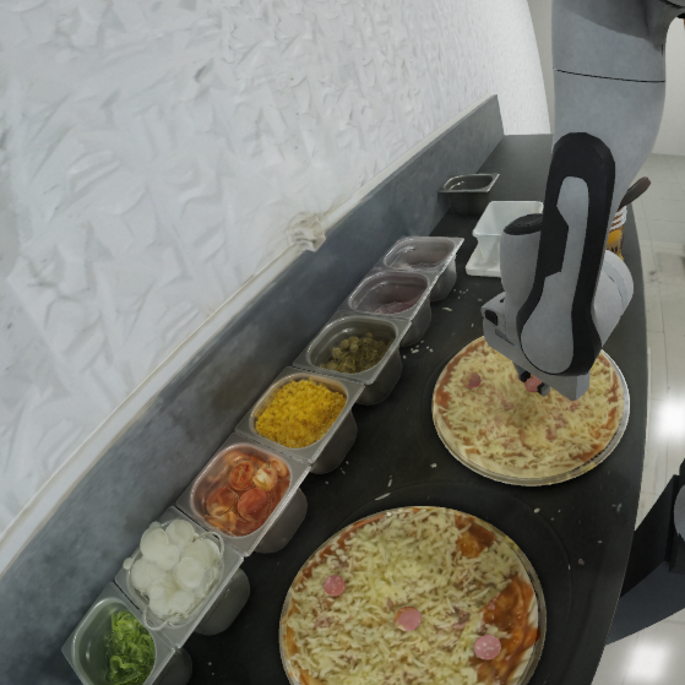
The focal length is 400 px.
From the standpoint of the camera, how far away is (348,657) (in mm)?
395

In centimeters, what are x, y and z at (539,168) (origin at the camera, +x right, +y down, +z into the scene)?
(81.3, -71.4, 139.1)

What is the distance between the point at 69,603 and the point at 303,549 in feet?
1.264

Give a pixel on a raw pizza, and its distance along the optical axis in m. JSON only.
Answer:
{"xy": [370, 673], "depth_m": 0.370}

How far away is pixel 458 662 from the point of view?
1.155 feet

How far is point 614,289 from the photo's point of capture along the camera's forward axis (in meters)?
0.360

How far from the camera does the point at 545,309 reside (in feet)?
1.146

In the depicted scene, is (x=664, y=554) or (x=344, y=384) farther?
(x=344, y=384)

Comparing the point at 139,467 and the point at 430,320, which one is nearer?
the point at 139,467

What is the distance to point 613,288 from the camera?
0.360m

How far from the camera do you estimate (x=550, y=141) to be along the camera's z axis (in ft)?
5.375

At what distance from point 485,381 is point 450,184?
33.71 inches

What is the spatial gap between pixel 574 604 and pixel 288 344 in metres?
0.637

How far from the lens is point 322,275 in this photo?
802 millimetres

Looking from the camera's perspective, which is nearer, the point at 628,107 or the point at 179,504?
the point at 628,107

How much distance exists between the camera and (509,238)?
433mm

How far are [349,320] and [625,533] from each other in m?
0.625

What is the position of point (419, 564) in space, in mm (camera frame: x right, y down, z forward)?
(101, 300, 473)
